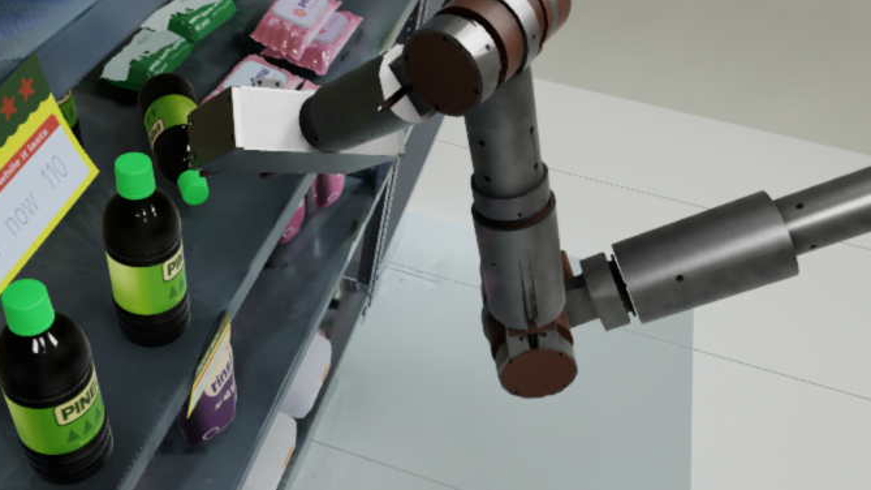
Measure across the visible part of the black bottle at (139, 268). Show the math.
Real size ≈ 6.4 cm
Opposite edges: (109, 273), (184, 263)
Apparent size = √((184 - 109)² + (273 - 263)²) = 76 px
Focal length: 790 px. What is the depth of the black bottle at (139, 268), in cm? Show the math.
Distance from the camera = focal length × real size / apparent size = 790 × 6.4 / 76 = 66.5 cm
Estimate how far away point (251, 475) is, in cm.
140.1
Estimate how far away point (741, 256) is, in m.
0.610
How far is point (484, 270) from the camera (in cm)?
58.1
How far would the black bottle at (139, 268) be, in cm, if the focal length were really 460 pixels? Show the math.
Distance from the camera = focal length × real size / apparent size = 460 × 6.4 / 76 = 38.7 cm
